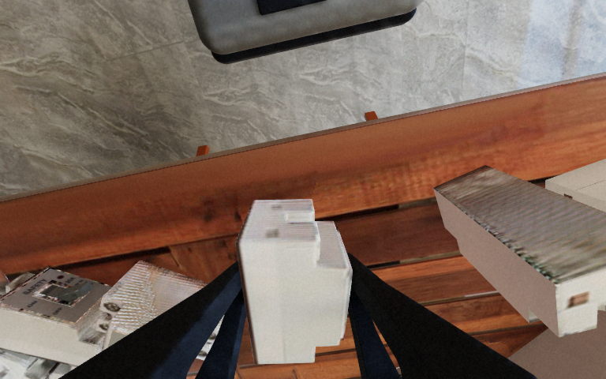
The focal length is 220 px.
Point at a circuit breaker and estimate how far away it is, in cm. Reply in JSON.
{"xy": [536, 242], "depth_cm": 8.7}
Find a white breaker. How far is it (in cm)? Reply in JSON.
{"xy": [283, 298], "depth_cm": 9.8}
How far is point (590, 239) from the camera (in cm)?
7.9
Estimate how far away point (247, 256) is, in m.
0.09
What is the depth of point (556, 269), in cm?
7.6
